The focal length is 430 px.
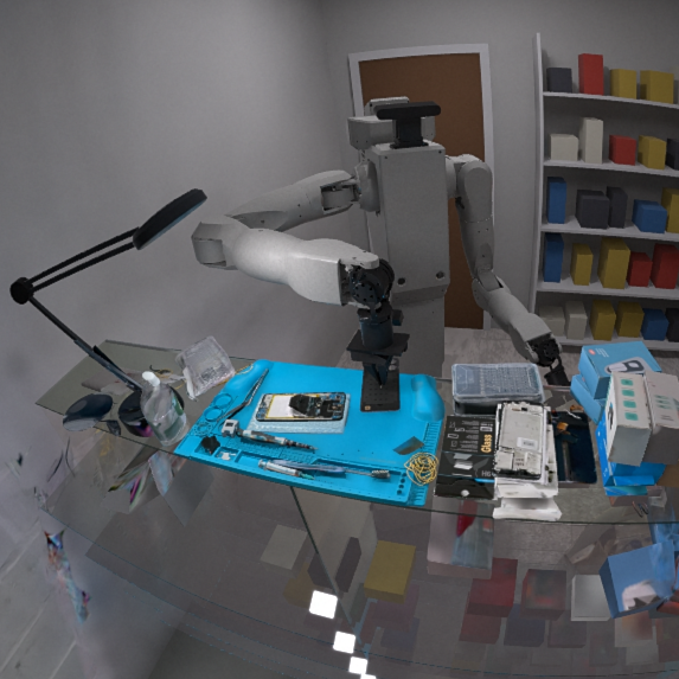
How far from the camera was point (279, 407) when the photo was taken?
0.82 metres

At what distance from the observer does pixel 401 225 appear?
114.7 cm

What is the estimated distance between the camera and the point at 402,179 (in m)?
1.08

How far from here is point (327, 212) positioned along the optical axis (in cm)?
116.0

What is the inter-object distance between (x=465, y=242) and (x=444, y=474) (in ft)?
3.04

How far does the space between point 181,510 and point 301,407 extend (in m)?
0.40

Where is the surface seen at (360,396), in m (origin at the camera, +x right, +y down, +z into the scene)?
(0.041, 0.112, 0.833)

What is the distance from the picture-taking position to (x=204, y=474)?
3.192 feet

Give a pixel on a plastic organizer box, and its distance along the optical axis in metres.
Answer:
(469, 386), 0.733 metres

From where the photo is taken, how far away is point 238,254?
0.83 meters

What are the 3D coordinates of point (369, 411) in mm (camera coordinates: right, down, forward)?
(54, 135, 787)

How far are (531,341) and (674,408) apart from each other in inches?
25.85

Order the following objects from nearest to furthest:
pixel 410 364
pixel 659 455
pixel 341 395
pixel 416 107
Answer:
pixel 659 455 < pixel 341 395 < pixel 416 107 < pixel 410 364

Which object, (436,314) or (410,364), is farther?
(410,364)

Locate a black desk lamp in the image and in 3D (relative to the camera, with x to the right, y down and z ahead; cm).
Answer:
(143, 237), at (-26.9, -13.5, 53.2)

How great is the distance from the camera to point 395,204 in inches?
43.80

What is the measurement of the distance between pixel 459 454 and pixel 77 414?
81.7 cm

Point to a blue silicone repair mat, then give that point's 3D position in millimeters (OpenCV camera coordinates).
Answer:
[283,377], at (-121, 82, 919)

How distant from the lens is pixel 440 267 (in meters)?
1.23

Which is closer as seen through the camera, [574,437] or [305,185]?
[574,437]
